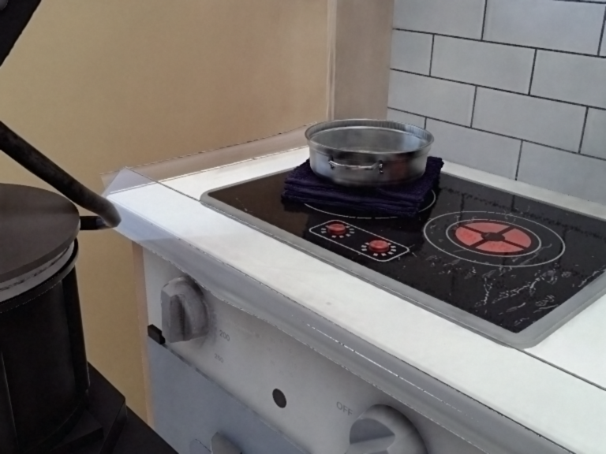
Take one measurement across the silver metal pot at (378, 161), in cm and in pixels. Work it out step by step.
Actual span ≈ 8.7 cm
Edges: (309, 153), (427, 153)
Span in pixels = 427 - 309 = 118 px
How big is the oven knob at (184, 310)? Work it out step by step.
Actual span ≈ 4.6 cm
Edges: (183, 275), (186, 341)
Span in pixels = sqrt((186 - 183)^2 + (341 - 275)^2) = 66 px
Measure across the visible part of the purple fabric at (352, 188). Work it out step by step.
Actual span ≈ 10.9 cm
Edges: (284, 189), (432, 187)
Span in pixels = sqrt((432 - 284)^2 + (189 - 187)^2) = 148 px
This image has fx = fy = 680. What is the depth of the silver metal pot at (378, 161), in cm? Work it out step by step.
Distance from the camera = focal length * actual span / span in pixels = 680 * 8.7 / 118 = 50.1 cm
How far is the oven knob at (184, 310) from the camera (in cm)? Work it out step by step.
Distance from the camera = focal length * actual span / span in pixels = 680 * 4.6 / 66 = 47.4 cm
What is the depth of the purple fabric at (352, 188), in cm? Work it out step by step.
Distance from the camera = focal length * actual span / span in pixels = 680 * 10.9 / 148 = 50.1 cm
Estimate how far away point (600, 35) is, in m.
0.490
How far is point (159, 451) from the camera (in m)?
0.272
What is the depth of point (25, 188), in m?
0.277
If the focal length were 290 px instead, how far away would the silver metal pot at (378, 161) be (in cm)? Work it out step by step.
Distance from the camera = focal length * actual span / span in pixels = 290 * 8.7 / 118 = 21.4 cm
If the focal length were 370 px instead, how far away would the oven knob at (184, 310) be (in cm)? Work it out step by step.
Distance from the camera = focal length * actual span / span in pixels = 370 * 4.6 / 66 = 25.8 cm
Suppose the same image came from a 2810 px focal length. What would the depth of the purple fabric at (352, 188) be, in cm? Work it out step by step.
Distance from the camera = focal length * actual span / span in pixels = 2810 * 10.9 / 148 = 207.0 cm
